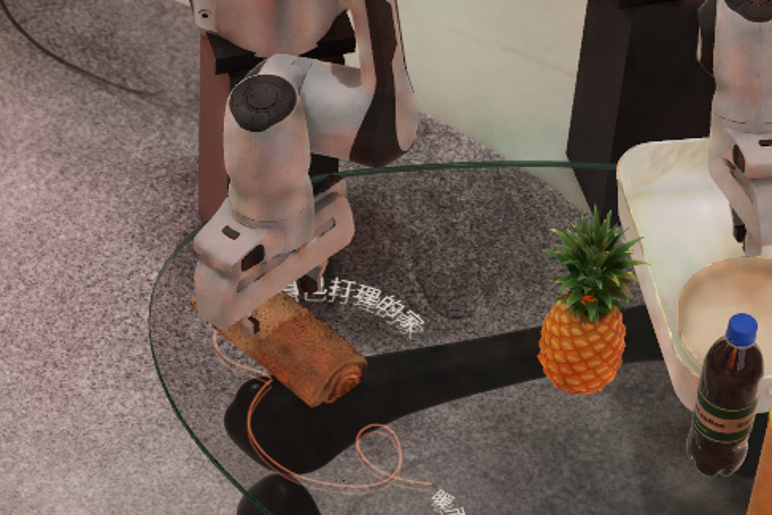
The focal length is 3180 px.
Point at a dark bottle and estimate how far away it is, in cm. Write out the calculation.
Position in the image: (731, 374)
Endpoints: (697, 388), (757, 401)
Size in pixels = √((757 − 697)² + (401 − 388)²) = 61 px
Real size ≈ 6.3 cm
Depth = focal length × real size / size in pixels = 3180 × 6.3 / 61 = 328.4 cm
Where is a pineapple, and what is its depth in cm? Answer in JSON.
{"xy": [594, 350], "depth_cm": 337.1}
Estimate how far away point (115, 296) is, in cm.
399.2
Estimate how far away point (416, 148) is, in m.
4.192
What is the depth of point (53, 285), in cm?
399.6
